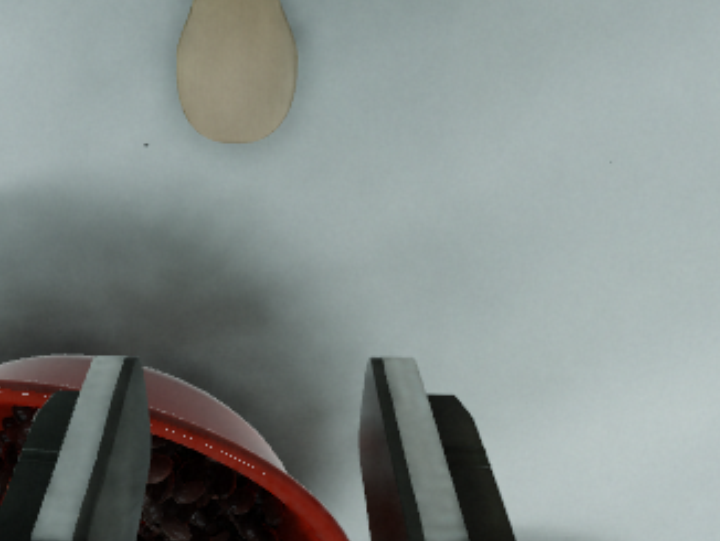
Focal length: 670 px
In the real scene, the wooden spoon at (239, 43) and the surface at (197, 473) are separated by 12.7 cm, point to point.
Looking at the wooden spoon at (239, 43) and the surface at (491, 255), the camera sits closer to the wooden spoon at (239, 43).
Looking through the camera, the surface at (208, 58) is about 15.1 cm away.
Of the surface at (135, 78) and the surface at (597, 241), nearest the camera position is the surface at (135, 78).
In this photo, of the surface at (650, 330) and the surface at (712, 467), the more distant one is the surface at (712, 467).
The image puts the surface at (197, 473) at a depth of 19.4 cm.
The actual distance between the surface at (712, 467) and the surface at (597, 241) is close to 14.7 cm.
